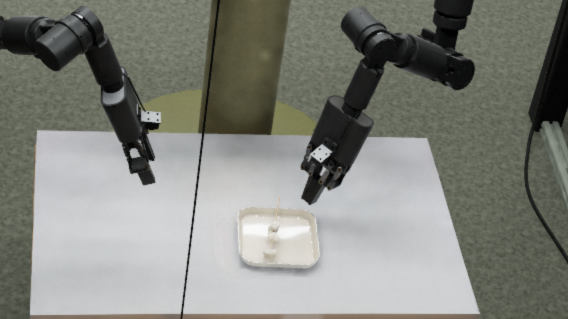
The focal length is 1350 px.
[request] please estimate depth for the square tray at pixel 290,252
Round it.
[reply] 2.5 m
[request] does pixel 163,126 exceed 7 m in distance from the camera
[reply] no
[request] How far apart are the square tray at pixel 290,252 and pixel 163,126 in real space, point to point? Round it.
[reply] 0.7 m
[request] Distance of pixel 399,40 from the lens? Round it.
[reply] 2.4 m
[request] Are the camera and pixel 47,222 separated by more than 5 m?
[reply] no
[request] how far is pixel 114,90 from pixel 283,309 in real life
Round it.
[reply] 0.5 m
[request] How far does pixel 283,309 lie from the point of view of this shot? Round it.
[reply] 2.4 m
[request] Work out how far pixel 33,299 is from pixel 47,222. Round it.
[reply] 0.2 m
